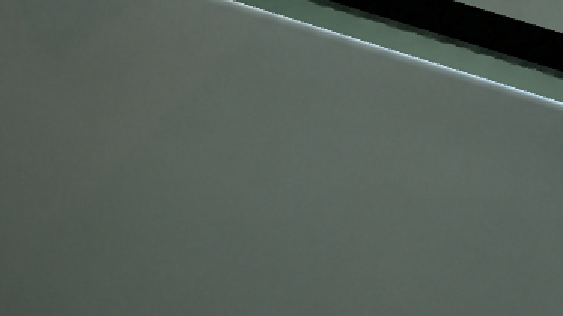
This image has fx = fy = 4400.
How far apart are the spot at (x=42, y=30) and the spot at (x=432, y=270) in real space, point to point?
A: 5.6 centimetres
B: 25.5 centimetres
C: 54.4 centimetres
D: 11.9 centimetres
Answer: D
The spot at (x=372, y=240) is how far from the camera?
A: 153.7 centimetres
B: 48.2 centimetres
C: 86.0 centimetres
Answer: C
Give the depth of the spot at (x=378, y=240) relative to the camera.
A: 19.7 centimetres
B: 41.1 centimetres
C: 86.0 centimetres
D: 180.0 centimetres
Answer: C
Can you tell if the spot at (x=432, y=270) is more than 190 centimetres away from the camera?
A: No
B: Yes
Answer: A
